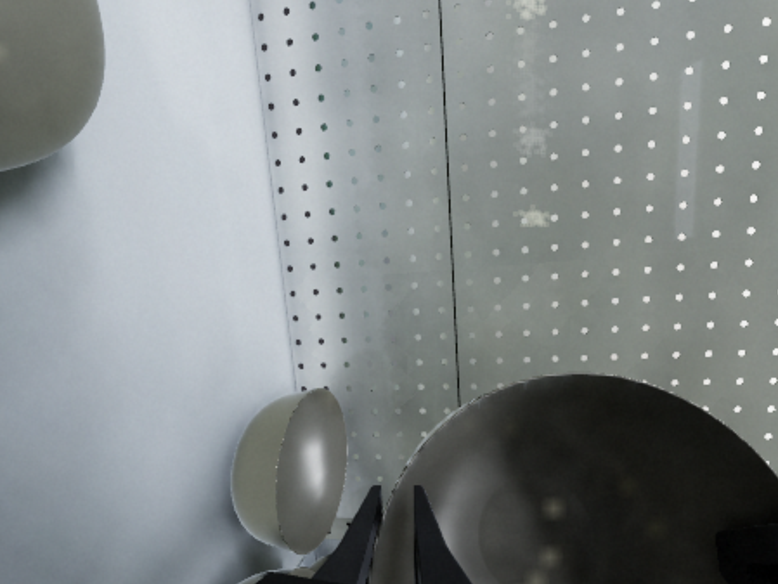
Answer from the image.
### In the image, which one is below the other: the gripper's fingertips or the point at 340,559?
the point at 340,559

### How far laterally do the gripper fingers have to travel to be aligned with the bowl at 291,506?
9.9cm left

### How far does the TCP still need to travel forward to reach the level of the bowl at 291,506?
12.5cm

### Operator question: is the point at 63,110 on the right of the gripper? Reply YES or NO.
NO

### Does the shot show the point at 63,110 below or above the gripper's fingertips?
above

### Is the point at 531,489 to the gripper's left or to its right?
right

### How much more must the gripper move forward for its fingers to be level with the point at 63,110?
4.4cm

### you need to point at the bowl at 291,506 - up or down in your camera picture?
down

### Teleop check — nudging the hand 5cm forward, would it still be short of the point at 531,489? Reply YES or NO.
NO

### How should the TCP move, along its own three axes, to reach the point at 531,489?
5.7cm right, 2.0cm down, 2.1cm forward

